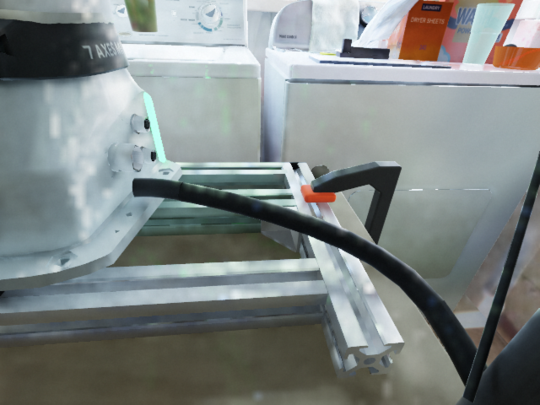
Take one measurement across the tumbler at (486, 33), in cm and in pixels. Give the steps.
True size: about 7.0 cm
Edges: (472, 26), (496, 38)
Apparent size = sqrt((496 - 472)^2 + (38 - 26)^2) = 27 px
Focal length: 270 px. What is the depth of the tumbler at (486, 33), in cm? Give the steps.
Distance = focal length * true size / apparent size = 270 * 7.0 / 27 = 70.0 cm
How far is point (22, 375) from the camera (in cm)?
17.8
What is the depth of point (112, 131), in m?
0.214
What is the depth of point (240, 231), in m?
0.310
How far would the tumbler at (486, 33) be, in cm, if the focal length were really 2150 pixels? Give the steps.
Distance = focal length * true size / apparent size = 2150 * 7.0 / 27 = 557.4 cm
